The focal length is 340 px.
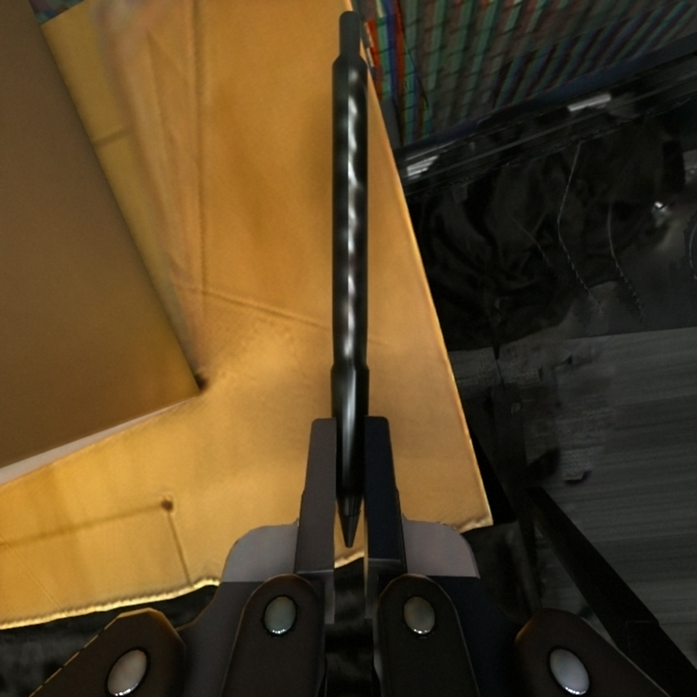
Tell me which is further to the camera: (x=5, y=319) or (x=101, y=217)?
(x=101, y=217)

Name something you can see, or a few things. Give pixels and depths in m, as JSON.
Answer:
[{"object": "pen", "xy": [352, 391], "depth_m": 0.088}]

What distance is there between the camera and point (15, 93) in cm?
12.1

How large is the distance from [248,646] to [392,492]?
0.110 feet

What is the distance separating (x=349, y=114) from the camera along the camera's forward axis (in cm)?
8.7

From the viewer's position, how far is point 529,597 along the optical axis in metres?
0.132

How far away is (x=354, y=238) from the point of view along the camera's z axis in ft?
0.288

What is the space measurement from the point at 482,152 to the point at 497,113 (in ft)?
0.325

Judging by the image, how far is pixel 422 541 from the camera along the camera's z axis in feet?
0.202

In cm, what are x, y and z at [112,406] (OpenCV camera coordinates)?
(-7.5, 1.8, 10.7)

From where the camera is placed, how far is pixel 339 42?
0.090 m

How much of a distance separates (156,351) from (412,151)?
0.905m

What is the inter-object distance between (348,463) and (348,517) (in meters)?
0.015

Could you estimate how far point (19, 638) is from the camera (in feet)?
0.582

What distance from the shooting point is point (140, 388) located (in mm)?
119

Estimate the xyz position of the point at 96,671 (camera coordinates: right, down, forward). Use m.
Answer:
(-0.032, 0.041, 0.043)

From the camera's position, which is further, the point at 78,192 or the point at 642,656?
the point at 642,656

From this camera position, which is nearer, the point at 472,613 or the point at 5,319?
the point at 472,613
